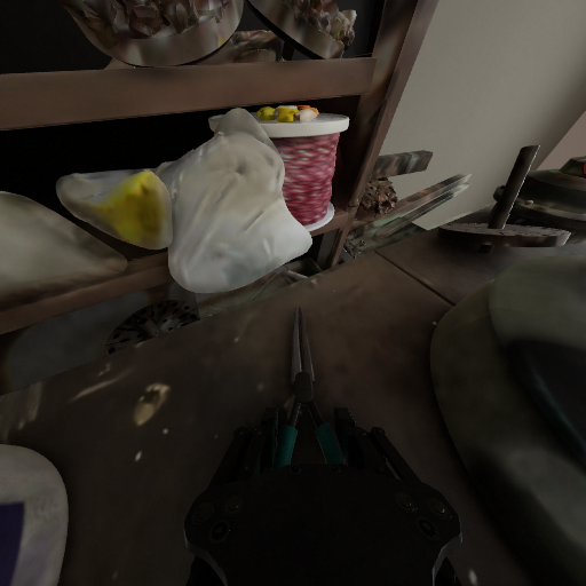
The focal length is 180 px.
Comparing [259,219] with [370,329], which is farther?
[370,329]

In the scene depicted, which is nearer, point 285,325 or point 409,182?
point 285,325

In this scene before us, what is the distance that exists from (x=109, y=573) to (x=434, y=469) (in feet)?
0.658

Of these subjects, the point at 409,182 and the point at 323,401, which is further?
the point at 409,182

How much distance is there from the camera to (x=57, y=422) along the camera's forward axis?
14.5cm

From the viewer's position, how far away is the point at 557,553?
0.279ft

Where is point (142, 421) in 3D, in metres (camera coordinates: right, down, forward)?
(-0.119, 0.102, 0.145)

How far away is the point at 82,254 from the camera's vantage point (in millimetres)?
144

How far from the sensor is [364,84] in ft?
0.533

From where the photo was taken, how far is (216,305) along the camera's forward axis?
296 millimetres

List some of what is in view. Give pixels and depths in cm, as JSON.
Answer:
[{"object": "white plastic bag", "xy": [207, 203], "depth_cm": 11.7}, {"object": "brown slotted disc", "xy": [543, 238], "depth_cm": 22.0}, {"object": "needle nose pliers", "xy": [305, 398], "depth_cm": 13.9}]

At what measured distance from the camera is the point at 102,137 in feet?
1.356

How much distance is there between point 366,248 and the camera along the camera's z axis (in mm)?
521

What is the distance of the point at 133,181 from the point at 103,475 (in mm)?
193

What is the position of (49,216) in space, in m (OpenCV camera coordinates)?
(-0.181, -0.057, 0.137)

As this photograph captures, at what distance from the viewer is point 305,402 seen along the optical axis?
13.8cm

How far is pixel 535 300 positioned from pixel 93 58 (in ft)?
2.430

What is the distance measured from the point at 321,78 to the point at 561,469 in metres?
0.280
